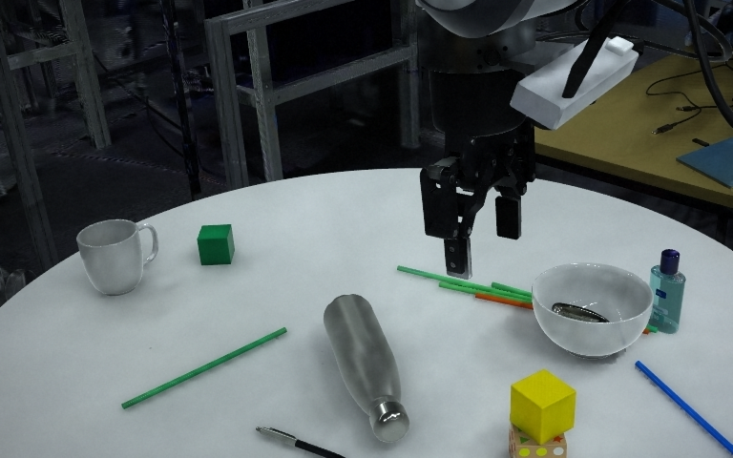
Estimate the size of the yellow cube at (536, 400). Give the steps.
Real size ≈ 7.8 cm
Edges: (514, 383), (571, 428)
Size in the image = sqrt((571 - 514)^2 + (428 - 383)^2) = 73 px
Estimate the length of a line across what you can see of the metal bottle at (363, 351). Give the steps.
Real size ≈ 6.8 cm
Edges: (337, 362), (387, 342)
Size in the image = sqrt((387 - 337)^2 + (362 - 342)^2) = 54 px
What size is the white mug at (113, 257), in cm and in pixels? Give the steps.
Real size ≈ 12.8 cm
Edges: (83, 265), (158, 246)
Size in the image = sqrt((158 - 83)^2 + (265 - 246)^2) = 77 px
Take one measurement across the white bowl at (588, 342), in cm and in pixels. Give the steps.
Real size ≈ 14.5 cm
Edges: (533, 310), (651, 310)
Size in the image = 651 - 533 = 118 px
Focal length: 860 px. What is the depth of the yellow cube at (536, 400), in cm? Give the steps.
Distance = focal length * real size / size in the image = 860 * 7.8 / 73 = 91.9 cm
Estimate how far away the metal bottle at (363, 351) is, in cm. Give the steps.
Distance = focal length * real size / size in the image = 860 * 6.8 / 54 = 108.3 cm
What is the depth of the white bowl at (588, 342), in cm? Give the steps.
Distance = focal length * real size / size in the image = 860 * 14.5 / 118 = 105.7 cm
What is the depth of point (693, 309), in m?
1.211
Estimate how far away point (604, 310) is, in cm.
118.1
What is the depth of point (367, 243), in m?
1.439
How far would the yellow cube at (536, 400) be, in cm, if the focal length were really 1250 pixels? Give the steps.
Distance = focal length * real size / size in the image = 1250 * 7.8 / 73 = 133.6 cm
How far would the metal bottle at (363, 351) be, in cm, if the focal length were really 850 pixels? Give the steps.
Distance = focal length * real size / size in the image = 850 * 6.8 / 54 = 107.0 cm
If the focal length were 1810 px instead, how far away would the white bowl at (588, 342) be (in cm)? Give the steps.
Distance = focal length * real size / size in the image = 1810 * 14.5 / 118 = 222.4 cm
